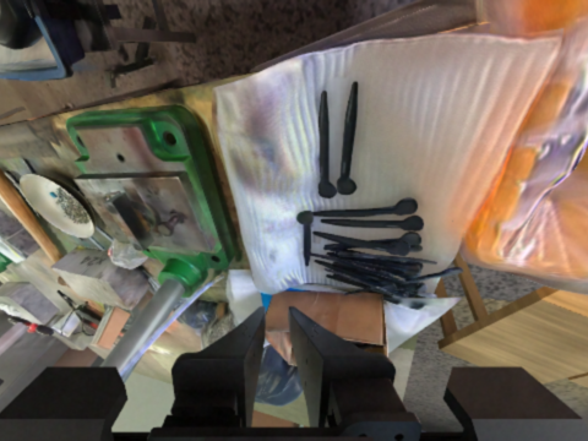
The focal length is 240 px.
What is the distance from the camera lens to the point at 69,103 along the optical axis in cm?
85.8

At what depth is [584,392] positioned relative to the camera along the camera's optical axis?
1280 mm

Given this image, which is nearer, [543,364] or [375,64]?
[375,64]

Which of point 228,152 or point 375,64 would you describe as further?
point 228,152

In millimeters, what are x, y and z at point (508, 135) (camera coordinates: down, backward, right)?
(-52, -164, 128)

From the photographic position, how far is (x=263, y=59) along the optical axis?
66.0 cm

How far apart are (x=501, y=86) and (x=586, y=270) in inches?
6.33

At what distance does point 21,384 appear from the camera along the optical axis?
1112mm

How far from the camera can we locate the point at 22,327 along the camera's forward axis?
0.509ft

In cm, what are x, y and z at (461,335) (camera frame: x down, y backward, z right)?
(25.5, -58.7, 36.3)

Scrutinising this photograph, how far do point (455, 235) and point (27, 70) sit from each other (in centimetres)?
74.1

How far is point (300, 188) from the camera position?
0.783ft

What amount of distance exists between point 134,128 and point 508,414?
0.939ft

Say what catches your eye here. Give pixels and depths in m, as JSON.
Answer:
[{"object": "green hand press", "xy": [140, 172], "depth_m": 0.239}, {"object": "white foam sheet", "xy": [462, 107], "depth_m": 0.164}, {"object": "black stake", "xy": [303, 216], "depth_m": 0.256}]

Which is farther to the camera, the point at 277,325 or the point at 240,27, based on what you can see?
the point at 240,27

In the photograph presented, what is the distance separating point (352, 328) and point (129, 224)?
0.920ft

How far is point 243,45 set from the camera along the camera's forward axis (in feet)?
2.125

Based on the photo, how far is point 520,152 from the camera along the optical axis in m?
0.171
